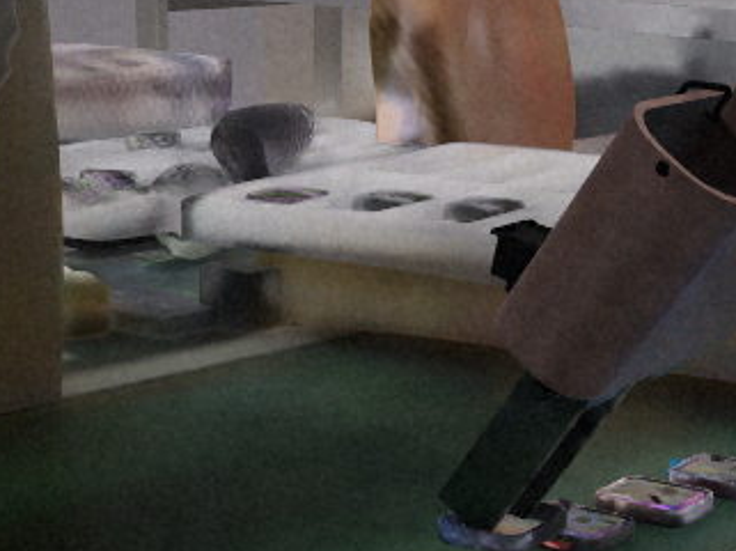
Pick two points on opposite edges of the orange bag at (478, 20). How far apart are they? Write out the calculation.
Real size ≈ 15.9 cm
Edge pixels: (369, 24), (563, 18)
Size in pixels = sqrt((563 - 369)^2 + (24 - 18)^2) = 194 px
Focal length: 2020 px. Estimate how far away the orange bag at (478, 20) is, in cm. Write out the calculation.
Distance from the camera = focal length * real size / size in pixels = 2020 * 15.9 / 194 = 165.6 cm
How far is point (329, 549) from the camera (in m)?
0.858
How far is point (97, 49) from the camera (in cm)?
222.5
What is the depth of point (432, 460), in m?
0.990
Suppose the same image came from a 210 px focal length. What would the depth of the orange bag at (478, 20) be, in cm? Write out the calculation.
Distance from the camera = focal length * real size / size in pixels = 210 * 15.9 / 194 = 17.2 cm
